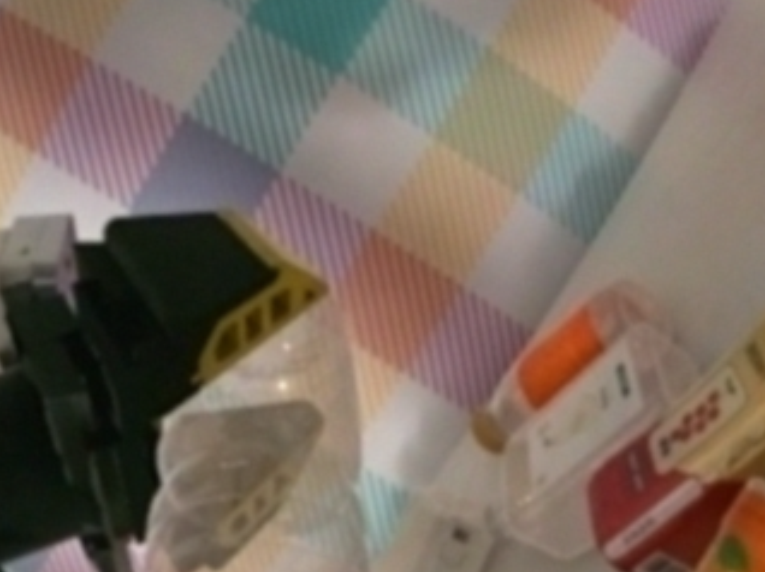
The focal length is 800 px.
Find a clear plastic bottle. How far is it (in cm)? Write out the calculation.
Pixel: (263, 484)
Edge pixels: (149, 523), (367, 523)
Span in pixels = 367 - 149 = 218 px
Real span: about 5.9 cm
Distance from the camera = focal length * real span / span in pixels = 800 * 5.9 / 218 = 21.7 cm
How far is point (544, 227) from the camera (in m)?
0.639
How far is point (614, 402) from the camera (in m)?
0.399
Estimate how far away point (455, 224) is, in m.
0.635
